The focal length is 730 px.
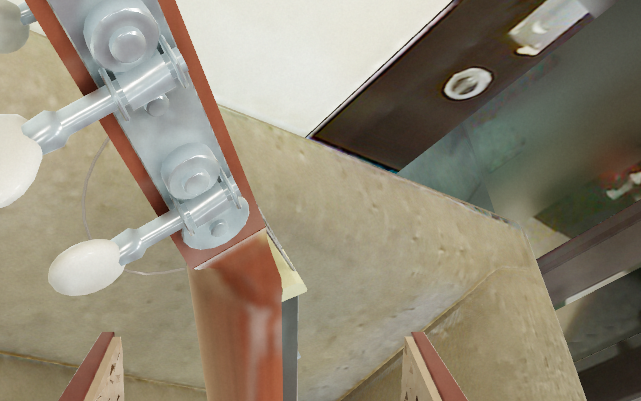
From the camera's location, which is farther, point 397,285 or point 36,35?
point 397,285

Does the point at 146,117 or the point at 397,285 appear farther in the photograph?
the point at 397,285

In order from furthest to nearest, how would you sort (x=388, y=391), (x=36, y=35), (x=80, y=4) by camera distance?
(x=388, y=391)
(x=36, y=35)
(x=80, y=4)

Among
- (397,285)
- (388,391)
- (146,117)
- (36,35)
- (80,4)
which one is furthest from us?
(388,391)

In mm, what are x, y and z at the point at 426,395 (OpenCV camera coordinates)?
(24, 45, 173)

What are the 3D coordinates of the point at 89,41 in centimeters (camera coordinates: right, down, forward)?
(-3.2, -2.2, 9.8)

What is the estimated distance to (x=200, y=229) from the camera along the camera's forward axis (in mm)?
147

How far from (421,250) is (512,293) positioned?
0.169m

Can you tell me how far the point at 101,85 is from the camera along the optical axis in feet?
0.355

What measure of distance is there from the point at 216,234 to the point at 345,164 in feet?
2.648

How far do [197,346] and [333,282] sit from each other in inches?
8.06

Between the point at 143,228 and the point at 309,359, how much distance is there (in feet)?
3.146

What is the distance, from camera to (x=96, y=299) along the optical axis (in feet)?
2.797

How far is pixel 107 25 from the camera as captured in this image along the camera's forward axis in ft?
0.317

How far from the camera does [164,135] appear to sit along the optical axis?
123 mm

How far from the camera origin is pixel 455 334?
1036 millimetres

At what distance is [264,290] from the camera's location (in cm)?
19.8

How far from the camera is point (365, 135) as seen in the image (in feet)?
3.223

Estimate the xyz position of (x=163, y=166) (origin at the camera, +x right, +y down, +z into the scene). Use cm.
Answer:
(-2.8, -0.6, 12.7)

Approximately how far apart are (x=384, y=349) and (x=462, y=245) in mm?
197

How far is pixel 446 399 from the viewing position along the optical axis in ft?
0.549

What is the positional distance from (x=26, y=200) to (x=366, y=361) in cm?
58.7
